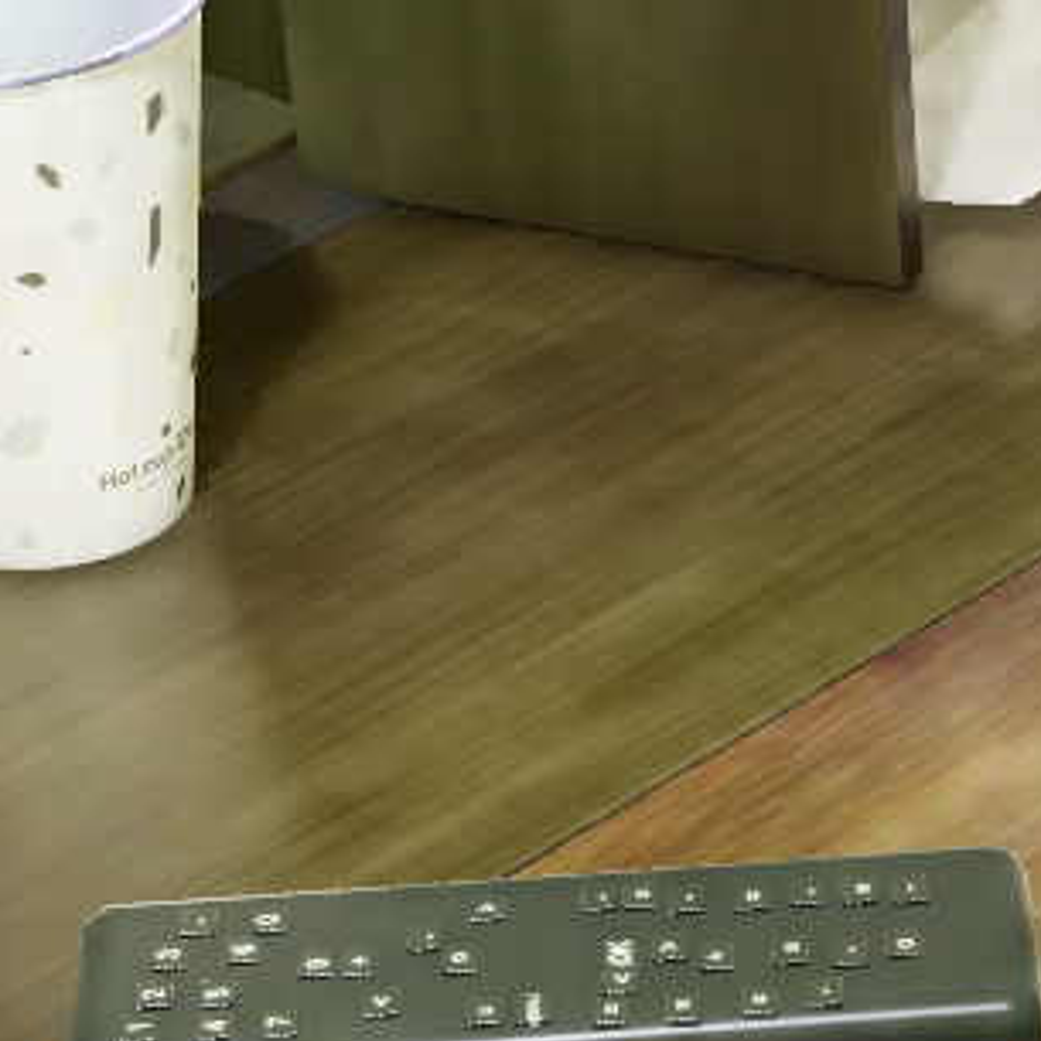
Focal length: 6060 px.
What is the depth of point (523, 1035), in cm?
101.9
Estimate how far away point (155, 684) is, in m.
1.178
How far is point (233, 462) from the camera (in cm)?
125.4
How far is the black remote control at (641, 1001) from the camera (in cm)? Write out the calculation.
Actual size ≈ 16.5 cm
Edge pixels: (68, 1040), (1040, 974)
Size in pixels = √((1040 − 68)² + (1040 − 974)²) = 974 px
Distance = focal length × actual size / size in pixels = 6060 × 16.5 / 974 = 102.7 cm
